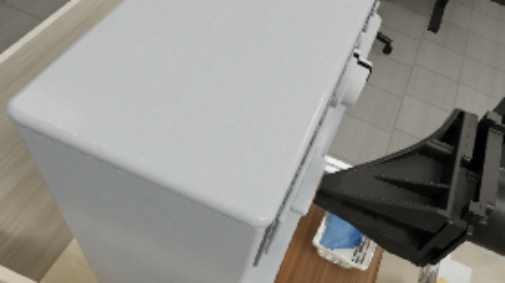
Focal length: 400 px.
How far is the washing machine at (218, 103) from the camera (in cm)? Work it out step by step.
True span ≈ 14.3 cm
Edges: (73, 43), (311, 142)
Apparent span = sqrt((311 - 73)^2 + (142 - 43)^2) = 258 px
Depth = focal length * true span / apparent span = 400 * 14.3 / 258 = 22.2 cm
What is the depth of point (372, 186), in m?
0.27
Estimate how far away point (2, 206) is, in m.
0.56
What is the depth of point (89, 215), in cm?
26.4
